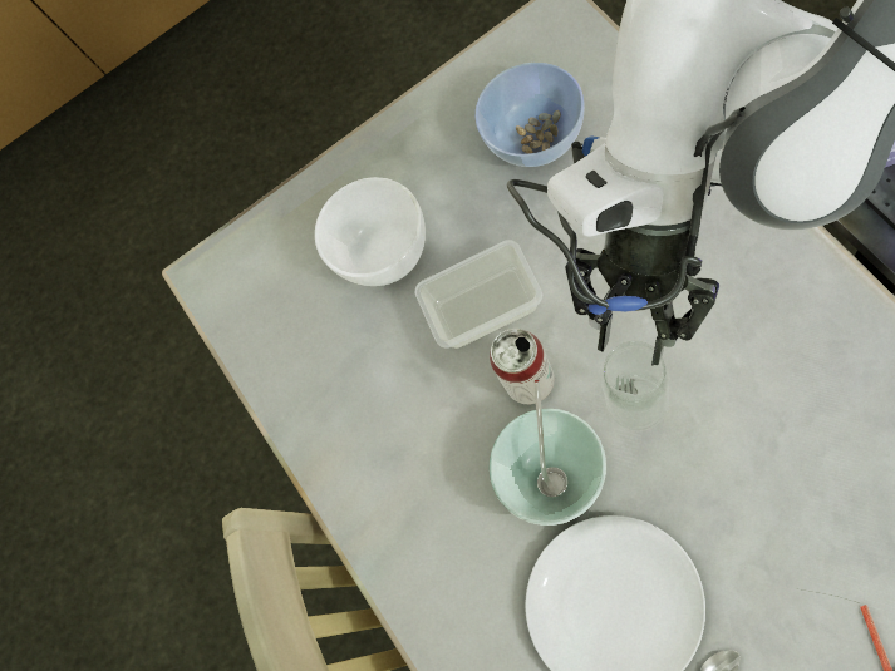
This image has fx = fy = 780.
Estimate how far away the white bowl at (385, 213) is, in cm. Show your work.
Real size ≈ 15.0 cm
Edges: (315, 231), (425, 231)
Apparent size = 425 - 315 = 110 px
Depth = focal length * real size / apparent size = 780 * 15.0 / 110 = 106.4 cm
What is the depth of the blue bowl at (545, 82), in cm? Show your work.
Real size ≈ 15.0 cm
Edges: (475, 114), (583, 114)
Apparent size = 583 - 475 = 108 px
Depth = focal length * real size / apparent size = 780 * 15.0 / 108 = 108.3 cm
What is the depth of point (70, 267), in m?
2.12
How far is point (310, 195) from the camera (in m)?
1.16
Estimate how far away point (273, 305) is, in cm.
111.3
